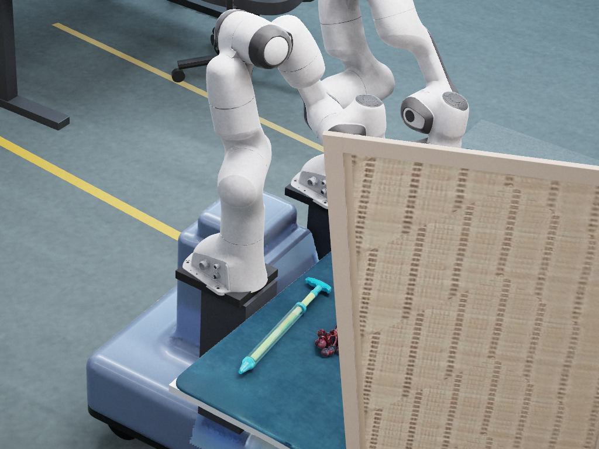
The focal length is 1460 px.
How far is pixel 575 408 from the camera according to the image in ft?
9.202

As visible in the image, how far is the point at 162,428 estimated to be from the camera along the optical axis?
4.092 m

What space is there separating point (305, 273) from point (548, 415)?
1.108 meters

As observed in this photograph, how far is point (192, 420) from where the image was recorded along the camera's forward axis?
400.5 cm

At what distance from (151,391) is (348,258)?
59.84 inches

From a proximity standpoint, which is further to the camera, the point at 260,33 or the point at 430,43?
the point at 430,43

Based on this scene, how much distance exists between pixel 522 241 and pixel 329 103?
1193 millimetres

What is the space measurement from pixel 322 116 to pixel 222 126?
0.341 meters

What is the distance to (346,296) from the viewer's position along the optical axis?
2739 mm

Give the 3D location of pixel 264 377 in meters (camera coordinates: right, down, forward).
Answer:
(-0.084, 0.363, 3.448)

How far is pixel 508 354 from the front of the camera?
2.760 metres

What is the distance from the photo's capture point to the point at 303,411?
132.28 inches

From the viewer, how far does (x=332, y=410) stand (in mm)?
3368

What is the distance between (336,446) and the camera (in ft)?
10.724

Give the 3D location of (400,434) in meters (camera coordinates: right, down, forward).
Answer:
(0.204, 0.422, 2.925)

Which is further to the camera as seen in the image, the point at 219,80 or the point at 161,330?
the point at 161,330

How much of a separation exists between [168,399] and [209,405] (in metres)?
0.694

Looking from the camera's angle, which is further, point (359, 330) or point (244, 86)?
point (244, 86)

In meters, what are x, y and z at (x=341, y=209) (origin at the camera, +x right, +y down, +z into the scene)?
(0.075, -0.027, 2.625)

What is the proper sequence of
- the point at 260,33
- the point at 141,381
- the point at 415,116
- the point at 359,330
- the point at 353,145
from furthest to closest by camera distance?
the point at 141,381, the point at 415,116, the point at 260,33, the point at 359,330, the point at 353,145

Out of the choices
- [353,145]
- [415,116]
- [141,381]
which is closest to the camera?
[353,145]

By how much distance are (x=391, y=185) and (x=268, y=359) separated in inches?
40.43

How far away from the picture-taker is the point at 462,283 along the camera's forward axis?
8.808 ft
